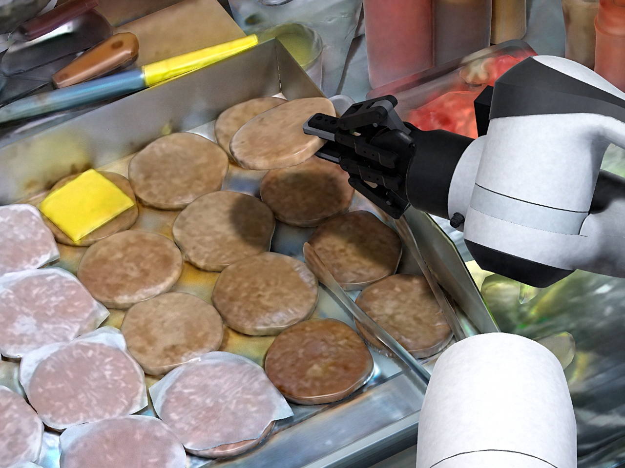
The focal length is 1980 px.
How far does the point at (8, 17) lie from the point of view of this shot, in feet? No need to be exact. approx. 7 feet
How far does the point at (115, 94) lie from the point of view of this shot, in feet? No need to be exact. approx. 7 feet
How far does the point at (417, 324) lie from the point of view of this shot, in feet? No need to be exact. approx. 6 feet
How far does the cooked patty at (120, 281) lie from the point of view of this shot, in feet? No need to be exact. approx. 6 feet
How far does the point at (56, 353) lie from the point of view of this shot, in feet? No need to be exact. approx. 6 feet
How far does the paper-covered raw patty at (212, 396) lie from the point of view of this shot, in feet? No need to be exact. approx. 6 feet
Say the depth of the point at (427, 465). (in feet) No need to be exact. approx. 4 feet
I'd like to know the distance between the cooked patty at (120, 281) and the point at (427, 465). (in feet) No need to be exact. approx. 2 feet
